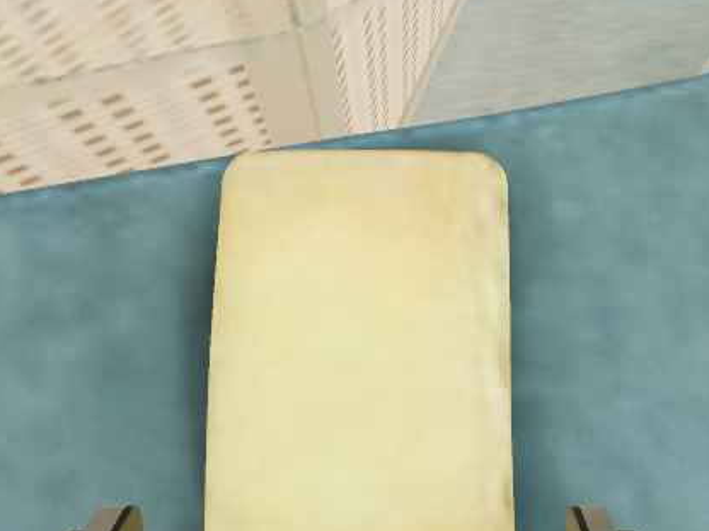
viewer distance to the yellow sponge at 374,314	20 centimetres
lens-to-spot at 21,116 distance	47 centimetres
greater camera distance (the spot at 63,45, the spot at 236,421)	The spot at 63,45
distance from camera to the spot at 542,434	22 centimetres
